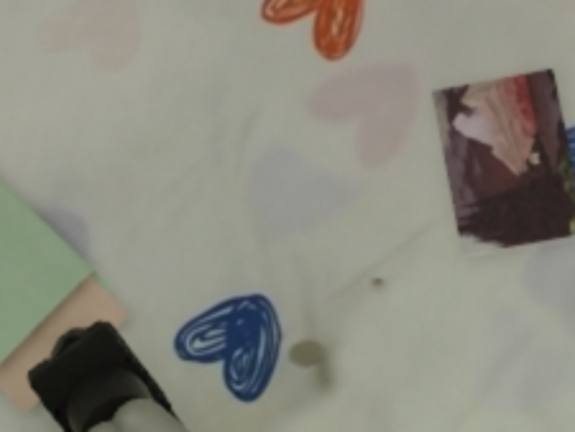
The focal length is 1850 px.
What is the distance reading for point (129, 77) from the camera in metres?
1.397

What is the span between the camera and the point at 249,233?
1.354 metres

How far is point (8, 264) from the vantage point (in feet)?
4.459

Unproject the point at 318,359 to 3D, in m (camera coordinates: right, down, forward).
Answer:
(0.022, 0.102, 1.324)

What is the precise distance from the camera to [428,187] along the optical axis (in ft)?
4.424

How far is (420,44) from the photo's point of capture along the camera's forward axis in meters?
1.378

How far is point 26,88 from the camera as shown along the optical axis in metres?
1.405

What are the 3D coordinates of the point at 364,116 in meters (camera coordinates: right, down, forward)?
(0.056, -0.073, 1.368)

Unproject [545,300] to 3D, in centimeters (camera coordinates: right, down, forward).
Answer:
(18.2, 6.0, 131.7)

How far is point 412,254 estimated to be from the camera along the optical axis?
4.385ft

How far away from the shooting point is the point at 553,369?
1.303m

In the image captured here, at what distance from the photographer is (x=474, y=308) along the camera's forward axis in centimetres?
132.1

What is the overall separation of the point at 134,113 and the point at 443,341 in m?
0.289
